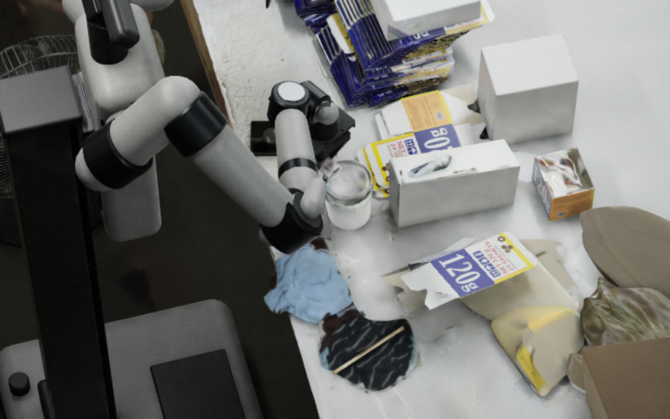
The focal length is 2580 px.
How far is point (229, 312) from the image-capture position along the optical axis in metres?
5.070

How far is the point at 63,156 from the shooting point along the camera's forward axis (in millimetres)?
4112

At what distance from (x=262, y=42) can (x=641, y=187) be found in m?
0.748

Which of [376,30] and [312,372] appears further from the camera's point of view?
[376,30]

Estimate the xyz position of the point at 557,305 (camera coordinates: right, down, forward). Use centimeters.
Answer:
(37.8, 16.3, 436.9)

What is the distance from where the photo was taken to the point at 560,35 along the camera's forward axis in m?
4.538

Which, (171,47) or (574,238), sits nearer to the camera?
(574,238)

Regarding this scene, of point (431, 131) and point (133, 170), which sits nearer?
point (133, 170)

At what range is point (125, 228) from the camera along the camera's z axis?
4.258 meters

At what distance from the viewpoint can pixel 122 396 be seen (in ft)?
16.207

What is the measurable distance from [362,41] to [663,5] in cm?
58.7

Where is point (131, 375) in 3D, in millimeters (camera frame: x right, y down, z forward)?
(-393, 320, 4967)

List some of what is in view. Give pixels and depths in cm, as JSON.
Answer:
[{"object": "dark striped rag", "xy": [356, 331], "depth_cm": 435.9}, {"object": "white block", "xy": [517, 76], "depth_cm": 448.6}, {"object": "white box", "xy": [447, 190], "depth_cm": 443.1}, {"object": "light blue rag", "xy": [297, 278], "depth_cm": 440.6}]

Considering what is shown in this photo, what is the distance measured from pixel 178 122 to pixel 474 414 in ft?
2.536

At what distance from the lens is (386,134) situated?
180.45 inches

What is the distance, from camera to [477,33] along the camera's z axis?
4.734 m

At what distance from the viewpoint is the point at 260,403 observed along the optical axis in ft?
16.943

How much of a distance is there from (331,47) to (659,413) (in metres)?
0.986
